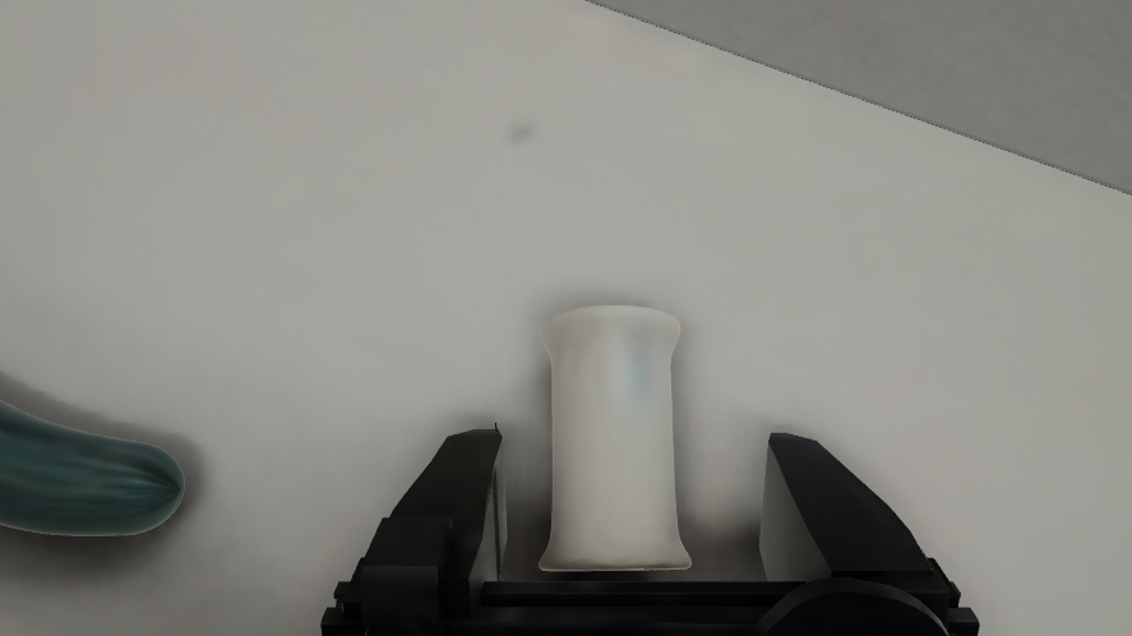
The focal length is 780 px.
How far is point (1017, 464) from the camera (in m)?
0.173
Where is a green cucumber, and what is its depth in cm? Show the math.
Pixel: (42, 469)
Opposite edges: (22, 529), (61, 425)
Size in the image = sqrt((61 - 22)^2 + (529 - 425)^2) = 111 px
Physical size ≈ 2.1 cm
Depth = focal length * physical size / size in the image = 780 * 2.1 / 111 = 14.8 cm
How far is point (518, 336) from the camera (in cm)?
18.2
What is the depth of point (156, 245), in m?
0.189
